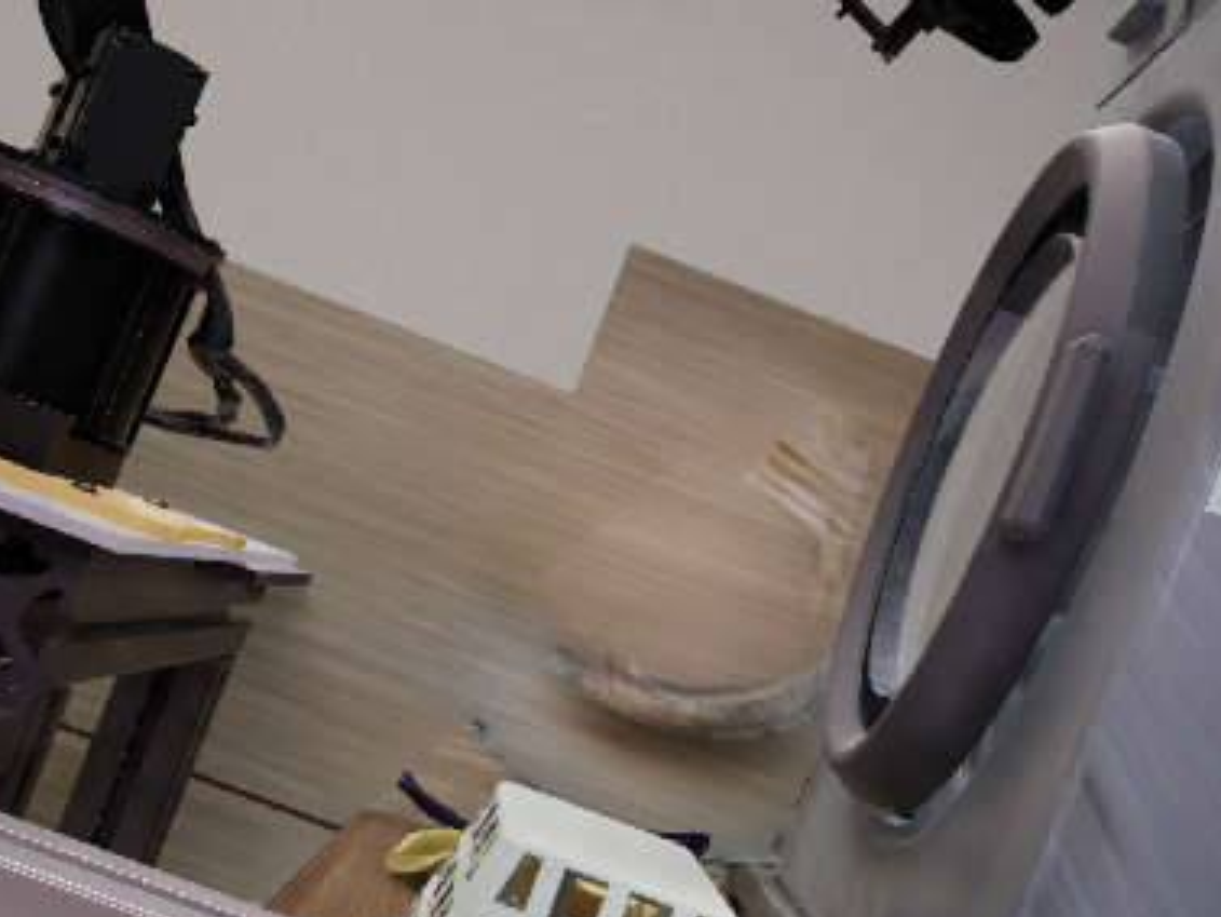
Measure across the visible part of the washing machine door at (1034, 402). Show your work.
Physical size: about 22.9 cm
Edges: (848, 792), (1162, 134)
Size in pixels = sqrt((1162 - 848)^2 + (792 - 134)^2) = 729 px
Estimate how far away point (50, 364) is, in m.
0.561
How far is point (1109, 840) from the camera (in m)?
0.437
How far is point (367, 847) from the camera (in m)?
0.717
